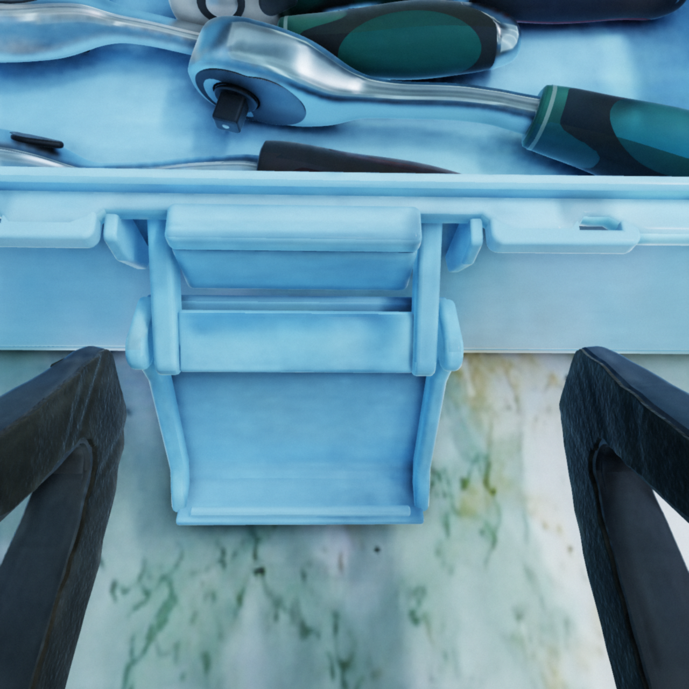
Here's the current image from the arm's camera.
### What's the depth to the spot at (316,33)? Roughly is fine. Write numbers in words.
sixteen centimetres

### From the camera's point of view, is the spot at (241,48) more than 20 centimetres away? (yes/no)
no

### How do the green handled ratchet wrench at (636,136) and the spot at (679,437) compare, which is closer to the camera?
the spot at (679,437)

